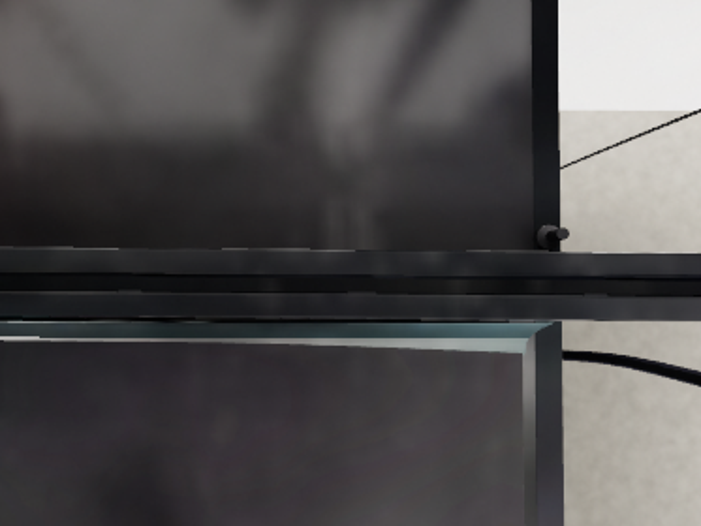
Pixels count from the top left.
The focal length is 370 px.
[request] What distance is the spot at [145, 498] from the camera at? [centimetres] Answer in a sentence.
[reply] Along the camera's viewing axis, the spot at [145, 498] is 10.4 cm out.
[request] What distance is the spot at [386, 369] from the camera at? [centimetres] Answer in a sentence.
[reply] Along the camera's viewing axis, the spot at [386, 369] is 12.7 cm out.
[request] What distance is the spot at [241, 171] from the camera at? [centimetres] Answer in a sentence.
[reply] Along the camera's viewing axis, the spot at [241, 171] is 12.5 cm out.
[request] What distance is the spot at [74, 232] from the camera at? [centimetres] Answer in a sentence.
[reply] Along the camera's viewing axis, the spot at [74, 232] is 11.0 cm out.
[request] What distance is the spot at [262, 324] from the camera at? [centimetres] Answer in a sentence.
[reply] Along the camera's viewing axis, the spot at [262, 324] is 10.9 cm out.
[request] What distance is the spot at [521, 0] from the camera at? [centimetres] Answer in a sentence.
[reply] Along the camera's viewing axis, the spot at [521, 0] is 15.3 cm out.
